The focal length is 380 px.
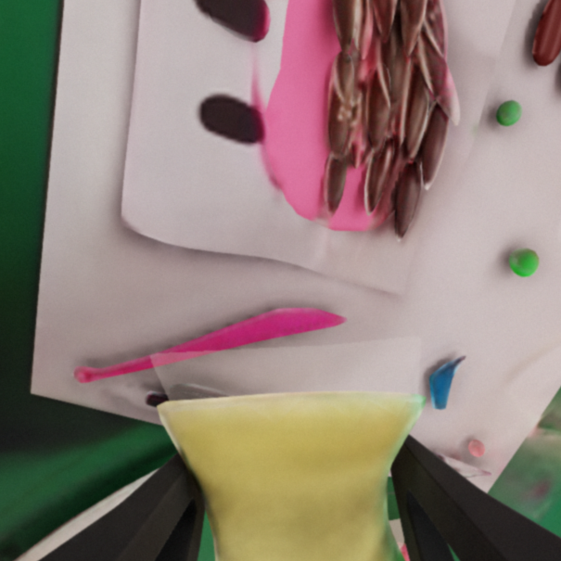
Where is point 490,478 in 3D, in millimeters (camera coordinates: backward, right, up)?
(-171, 101, -95)

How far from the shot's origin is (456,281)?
0.140 metres

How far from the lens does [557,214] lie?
0.131m

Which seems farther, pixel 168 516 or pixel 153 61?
pixel 153 61

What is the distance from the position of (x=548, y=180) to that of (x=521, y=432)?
0.111 meters

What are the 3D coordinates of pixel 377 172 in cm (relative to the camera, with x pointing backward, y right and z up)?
(-11.8, 3.1, 3.4)

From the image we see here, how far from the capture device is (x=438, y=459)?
0.263 ft

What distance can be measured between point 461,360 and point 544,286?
0.139 feet

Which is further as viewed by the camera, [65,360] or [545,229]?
[65,360]

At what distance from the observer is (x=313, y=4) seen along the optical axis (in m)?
0.110

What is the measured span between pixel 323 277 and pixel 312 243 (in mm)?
16

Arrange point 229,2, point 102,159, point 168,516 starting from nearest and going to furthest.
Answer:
point 168,516
point 229,2
point 102,159

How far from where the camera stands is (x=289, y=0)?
11.1cm

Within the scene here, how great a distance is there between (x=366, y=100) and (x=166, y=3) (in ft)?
0.196

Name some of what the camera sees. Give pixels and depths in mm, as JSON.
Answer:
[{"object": "green bead", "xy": [523, 260], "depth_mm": 128}]

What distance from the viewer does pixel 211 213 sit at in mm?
123

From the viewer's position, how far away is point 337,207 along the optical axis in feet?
0.401

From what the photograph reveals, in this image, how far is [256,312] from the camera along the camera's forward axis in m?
0.146
